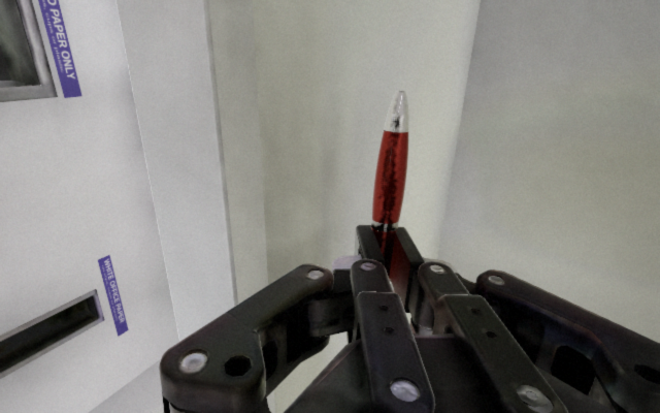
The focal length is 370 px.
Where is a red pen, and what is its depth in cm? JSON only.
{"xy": [388, 179], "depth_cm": 14.9}
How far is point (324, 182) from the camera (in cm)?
16.8
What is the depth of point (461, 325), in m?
0.09
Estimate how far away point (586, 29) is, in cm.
29.7
